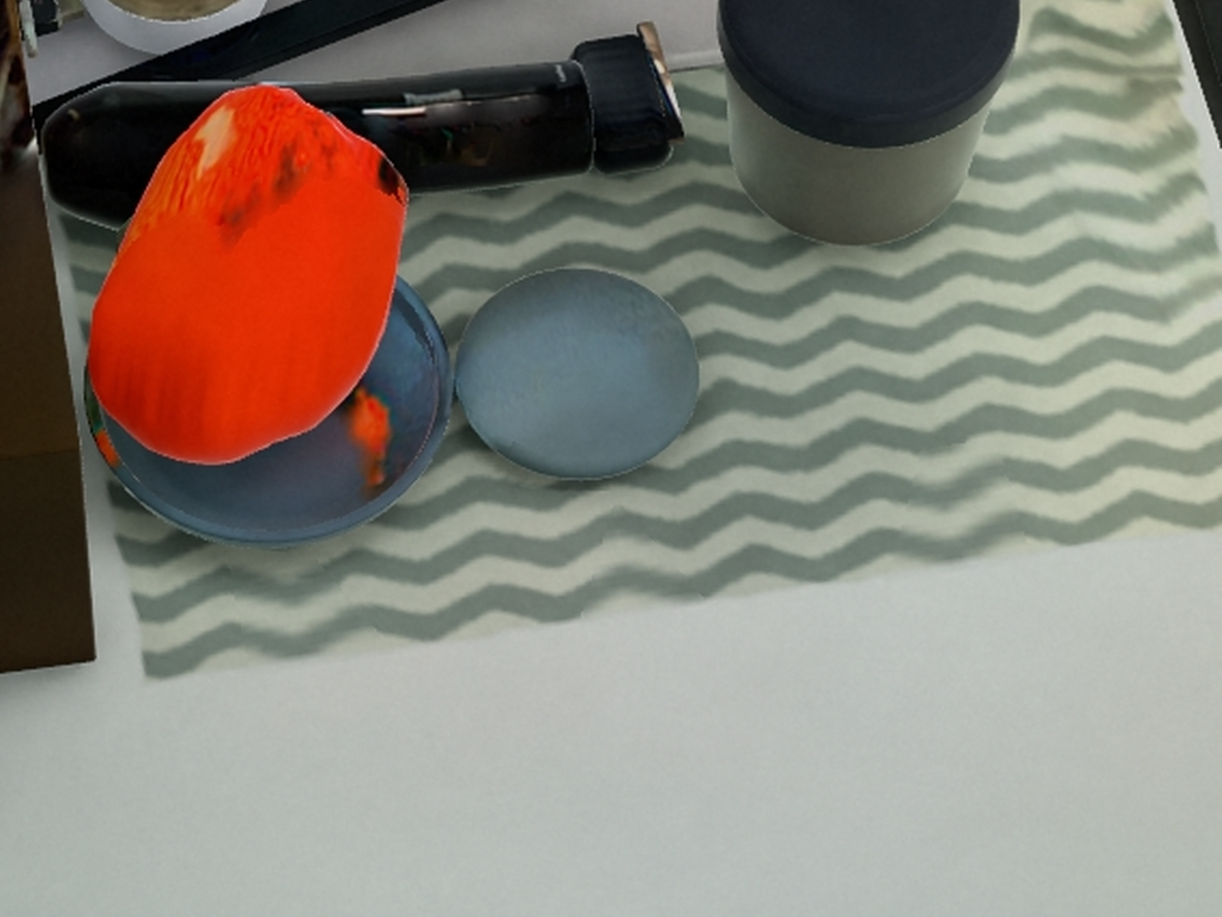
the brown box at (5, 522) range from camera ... 141 centimeters
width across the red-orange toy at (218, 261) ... 7 centimeters
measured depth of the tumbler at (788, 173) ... 152 centimeters
